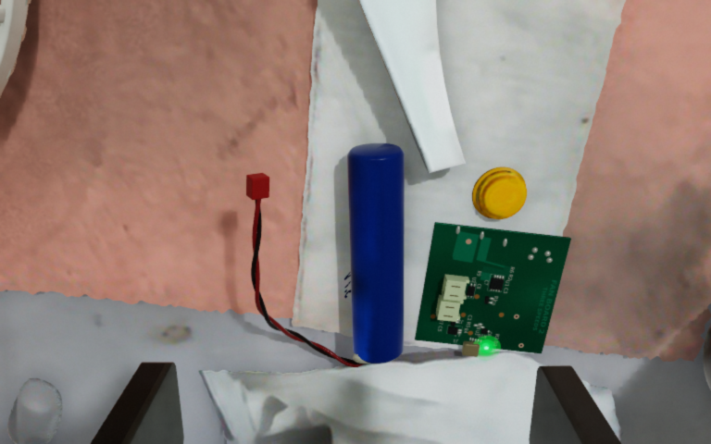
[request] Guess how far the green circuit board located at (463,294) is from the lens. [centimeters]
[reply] About 20.5 cm
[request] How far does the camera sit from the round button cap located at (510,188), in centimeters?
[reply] About 19.4 cm
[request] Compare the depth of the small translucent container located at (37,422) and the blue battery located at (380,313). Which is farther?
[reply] The small translucent container
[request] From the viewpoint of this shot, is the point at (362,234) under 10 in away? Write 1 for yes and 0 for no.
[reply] 1
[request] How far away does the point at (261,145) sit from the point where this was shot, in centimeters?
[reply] About 19.7 cm
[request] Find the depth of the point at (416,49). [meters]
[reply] About 0.169 m
